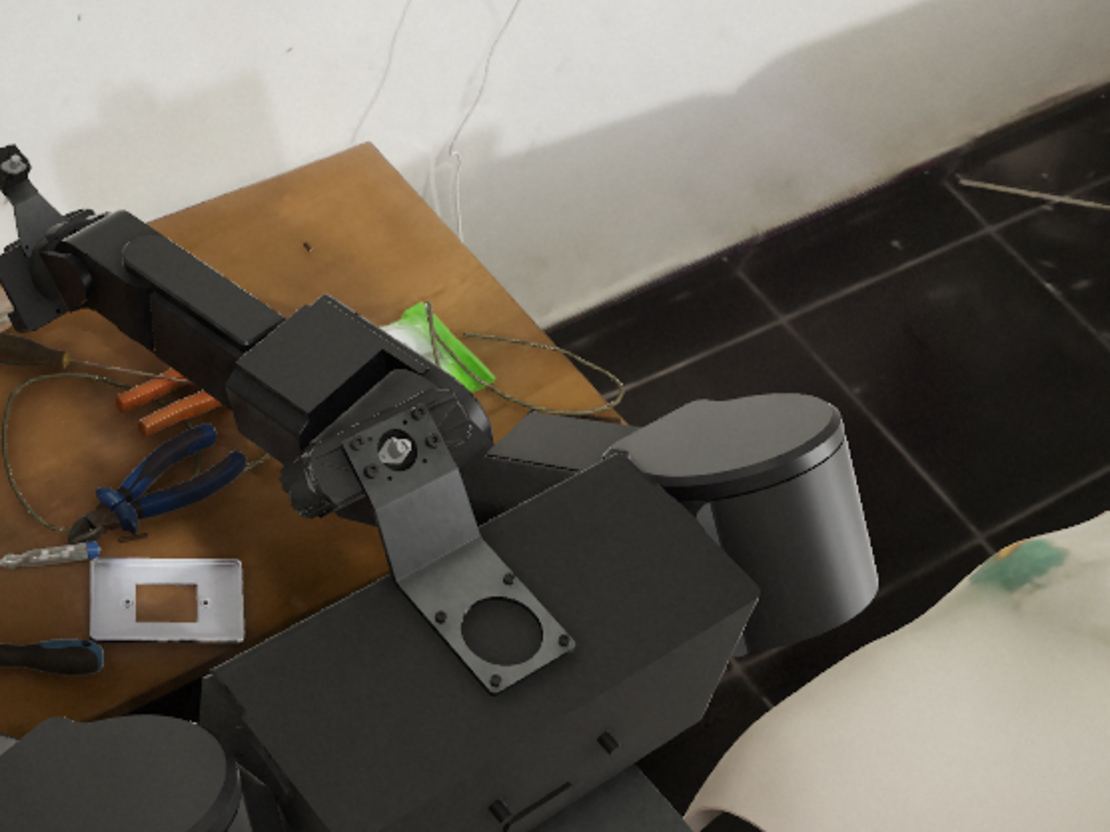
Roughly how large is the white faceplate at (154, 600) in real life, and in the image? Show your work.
Physical span ≈ 11.9 cm
Edges: (90, 600), (243, 600)
Span in the image = 243 − 90 = 153 px
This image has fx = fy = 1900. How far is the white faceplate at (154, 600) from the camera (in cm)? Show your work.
Depth = focal length × physical span ÷ span in the image = 1900 × 11.9 ÷ 153 = 147.8 cm
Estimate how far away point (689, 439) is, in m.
1.047
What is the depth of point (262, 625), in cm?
150.3
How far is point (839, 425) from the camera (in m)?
1.014
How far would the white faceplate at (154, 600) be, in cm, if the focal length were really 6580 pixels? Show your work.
Depth = focal length × physical span ÷ span in the image = 6580 × 11.9 ÷ 153 = 511.8 cm
